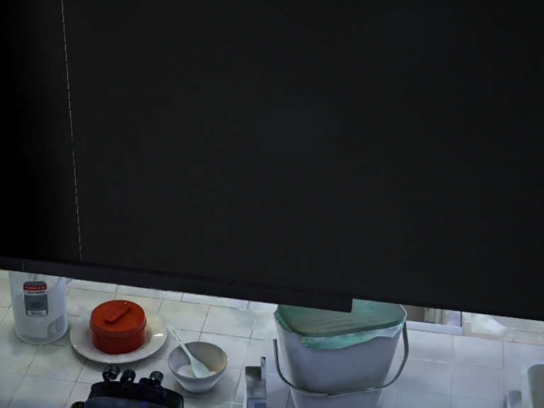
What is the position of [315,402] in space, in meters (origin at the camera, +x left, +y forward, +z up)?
(-0.088, 2.392, -0.400)

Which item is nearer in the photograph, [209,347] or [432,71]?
[432,71]

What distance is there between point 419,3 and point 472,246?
0.41 meters

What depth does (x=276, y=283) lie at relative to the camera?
1.97m

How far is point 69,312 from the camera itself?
2.71 m

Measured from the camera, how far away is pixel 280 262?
1.95 meters

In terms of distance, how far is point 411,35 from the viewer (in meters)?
1.71

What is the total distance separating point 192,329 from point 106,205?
0.79 metres

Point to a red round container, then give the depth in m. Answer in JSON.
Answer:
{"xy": [110, 317], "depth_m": 2.566}

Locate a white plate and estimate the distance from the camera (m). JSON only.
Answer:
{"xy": [149, 348], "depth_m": 2.572}

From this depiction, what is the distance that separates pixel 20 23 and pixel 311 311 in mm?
869

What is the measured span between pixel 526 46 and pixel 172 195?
1.990 ft

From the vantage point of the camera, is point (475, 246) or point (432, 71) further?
point (475, 246)

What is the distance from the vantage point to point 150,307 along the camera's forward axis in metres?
2.74

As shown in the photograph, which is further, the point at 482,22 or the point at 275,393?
the point at 275,393

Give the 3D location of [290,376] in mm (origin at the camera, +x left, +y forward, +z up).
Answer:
(-38, 2399, -348)

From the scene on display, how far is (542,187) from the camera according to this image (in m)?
1.80

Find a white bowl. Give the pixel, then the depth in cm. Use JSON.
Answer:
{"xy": [215, 357], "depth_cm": 252.9}

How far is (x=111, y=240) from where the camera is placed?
77.88 inches

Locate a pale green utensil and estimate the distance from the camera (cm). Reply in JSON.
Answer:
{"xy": [197, 367], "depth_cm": 250.7}

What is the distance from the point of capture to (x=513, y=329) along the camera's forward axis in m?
2.72
